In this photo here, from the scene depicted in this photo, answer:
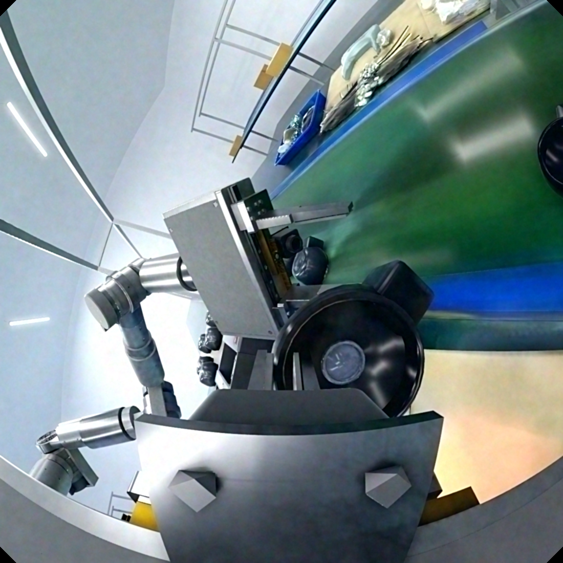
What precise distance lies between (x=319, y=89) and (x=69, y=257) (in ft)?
5.236

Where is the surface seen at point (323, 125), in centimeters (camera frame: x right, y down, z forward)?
(12.5, -46.4, 69.4)

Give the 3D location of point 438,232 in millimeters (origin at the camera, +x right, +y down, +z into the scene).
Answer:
(194, -61, 287)

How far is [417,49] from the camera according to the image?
344 mm

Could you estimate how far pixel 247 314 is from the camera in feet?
0.841

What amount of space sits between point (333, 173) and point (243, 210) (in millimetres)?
480

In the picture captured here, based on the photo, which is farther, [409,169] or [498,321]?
[409,169]

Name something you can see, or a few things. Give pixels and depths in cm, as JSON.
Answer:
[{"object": "blue tray", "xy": [316, 122], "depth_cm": 75.0}]

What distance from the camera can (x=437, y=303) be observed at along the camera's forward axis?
0.261 metres

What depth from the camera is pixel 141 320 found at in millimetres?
359

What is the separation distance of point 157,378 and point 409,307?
47.4 centimetres

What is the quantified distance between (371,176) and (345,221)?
101mm

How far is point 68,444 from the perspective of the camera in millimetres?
401

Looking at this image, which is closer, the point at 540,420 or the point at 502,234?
the point at 540,420

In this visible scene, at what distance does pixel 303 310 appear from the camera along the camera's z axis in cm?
12.0

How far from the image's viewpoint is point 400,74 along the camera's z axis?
0.403m

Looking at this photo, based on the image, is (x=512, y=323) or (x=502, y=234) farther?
(x=502, y=234)

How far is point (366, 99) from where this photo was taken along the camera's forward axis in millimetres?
493
